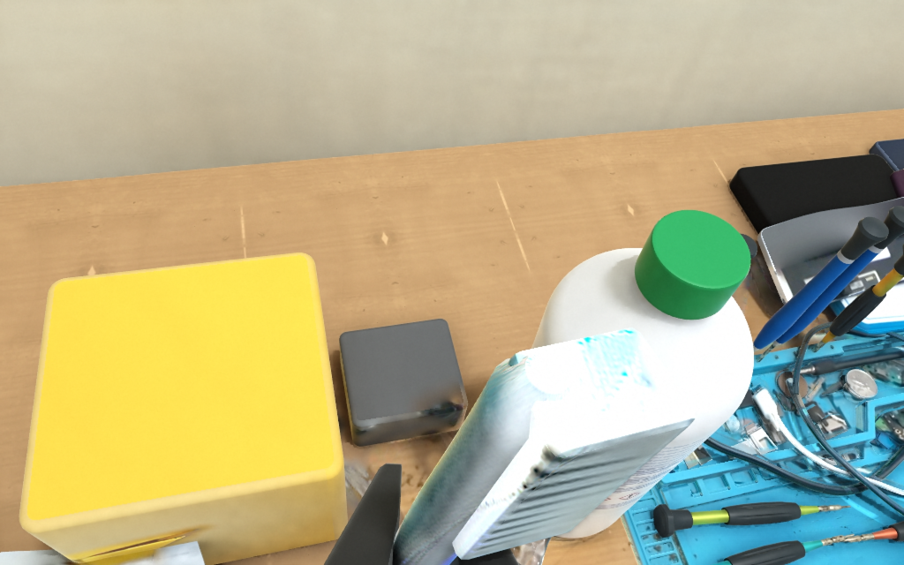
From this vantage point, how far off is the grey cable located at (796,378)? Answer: Depth: 43.8 centimetres.
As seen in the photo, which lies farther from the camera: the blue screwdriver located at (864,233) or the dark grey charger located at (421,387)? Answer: The dark grey charger is further away.
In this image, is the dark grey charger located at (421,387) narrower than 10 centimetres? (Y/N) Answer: Y
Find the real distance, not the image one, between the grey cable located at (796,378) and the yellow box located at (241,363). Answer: It comes to 35.2 centimetres.
